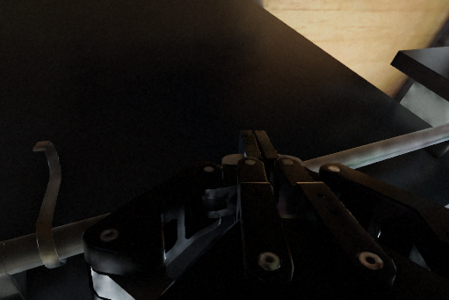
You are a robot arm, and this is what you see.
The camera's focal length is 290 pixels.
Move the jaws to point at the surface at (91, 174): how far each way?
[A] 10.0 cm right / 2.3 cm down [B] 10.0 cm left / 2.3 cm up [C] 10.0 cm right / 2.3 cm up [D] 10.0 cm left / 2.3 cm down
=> D
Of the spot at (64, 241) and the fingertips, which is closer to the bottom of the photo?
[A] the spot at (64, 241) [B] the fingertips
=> A
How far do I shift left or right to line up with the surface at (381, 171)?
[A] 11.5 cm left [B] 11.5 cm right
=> B
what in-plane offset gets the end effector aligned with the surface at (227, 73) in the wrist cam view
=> 0.1 cm left / 1.2 cm up.
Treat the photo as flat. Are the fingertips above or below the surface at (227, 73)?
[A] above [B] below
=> B
